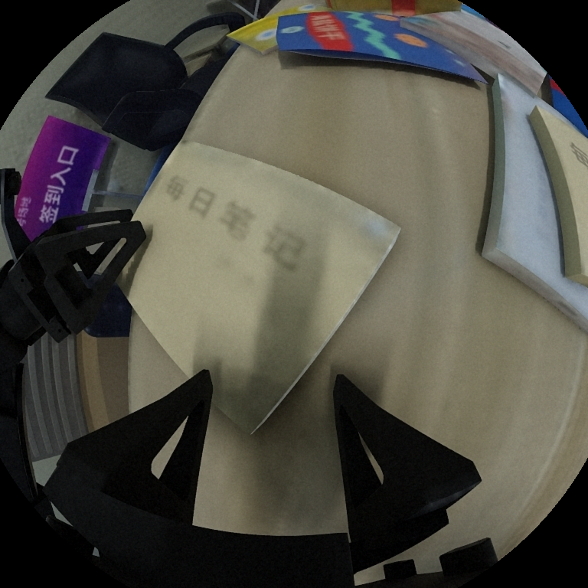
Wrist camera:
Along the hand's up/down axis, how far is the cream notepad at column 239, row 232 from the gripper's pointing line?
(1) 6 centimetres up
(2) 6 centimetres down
1
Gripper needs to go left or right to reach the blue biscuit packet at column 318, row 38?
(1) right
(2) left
1
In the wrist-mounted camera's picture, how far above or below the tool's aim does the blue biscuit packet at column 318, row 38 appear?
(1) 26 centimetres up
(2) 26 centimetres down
1
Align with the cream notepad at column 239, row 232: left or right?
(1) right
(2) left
2
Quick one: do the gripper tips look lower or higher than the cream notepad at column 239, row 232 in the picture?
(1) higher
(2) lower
2
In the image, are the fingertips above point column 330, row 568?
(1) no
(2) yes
2
